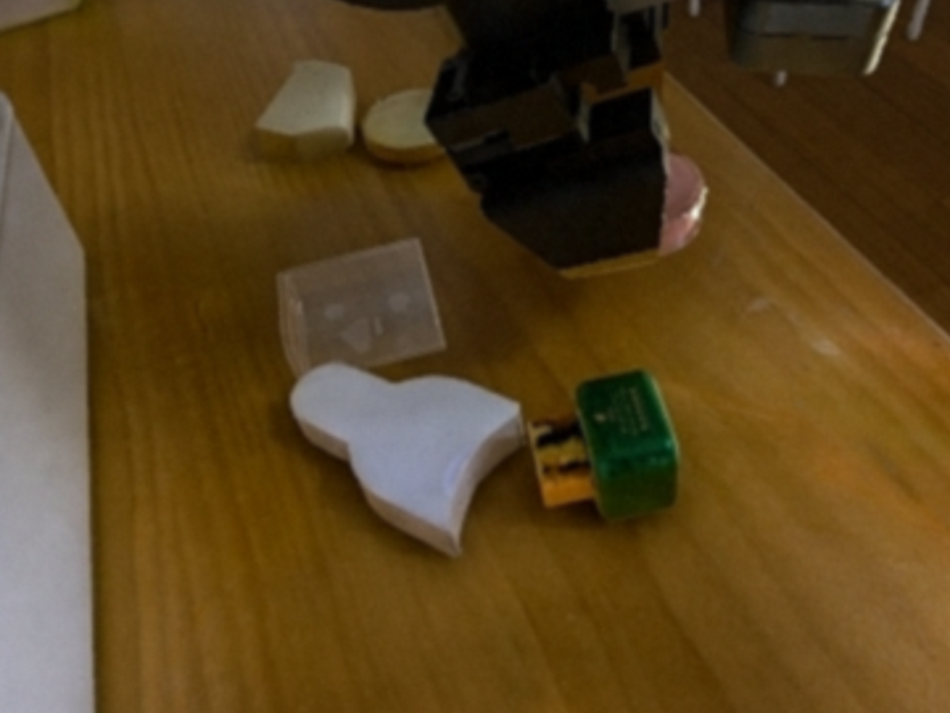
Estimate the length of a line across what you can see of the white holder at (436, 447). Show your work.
Physical size ≈ 5.2 cm
Edge pixels: (366, 496), (431, 375)
Size in the image = √((431 - 366)² + (496 - 375)²) = 137 px
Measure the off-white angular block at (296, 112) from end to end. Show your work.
Physical size ≈ 4.7 cm
Edge pixels: (263, 112), (352, 112)
Size in the image = 352 - 263 = 89 px
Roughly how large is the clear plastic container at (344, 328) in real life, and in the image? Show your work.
Physical size ≈ 6.0 cm
Edge pixels: (282, 330), (432, 292)
Size in the image = √((432 - 282)² + (330 - 292)²) = 155 px
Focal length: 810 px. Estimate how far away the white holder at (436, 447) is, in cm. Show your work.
Depth = focal length × physical size / size in the image = 810 × 5.2 / 137 = 30.7 cm
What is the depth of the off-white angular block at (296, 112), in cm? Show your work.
Depth = focal length × physical size / size in the image = 810 × 4.7 / 89 = 42.8 cm
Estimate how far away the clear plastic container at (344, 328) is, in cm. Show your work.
Depth = focal length × physical size / size in the image = 810 × 6.0 / 155 = 31.4 cm
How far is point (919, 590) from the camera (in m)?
0.255
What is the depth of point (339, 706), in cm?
24.9
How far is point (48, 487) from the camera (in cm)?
26.5
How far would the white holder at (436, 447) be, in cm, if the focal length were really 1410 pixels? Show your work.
Depth = focal length × physical size / size in the image = 1410 × 5.2 / 137 = 53.5 cm
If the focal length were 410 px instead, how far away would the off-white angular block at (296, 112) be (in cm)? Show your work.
Depth = focal length × physical size / size in the image = 410 × 4.7 / 89 = 21.7 cm
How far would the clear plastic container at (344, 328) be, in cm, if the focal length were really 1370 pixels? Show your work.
Depth = focal length × physical size / size in the image = 1370 × 6.0 / 155 = 53.0 cm
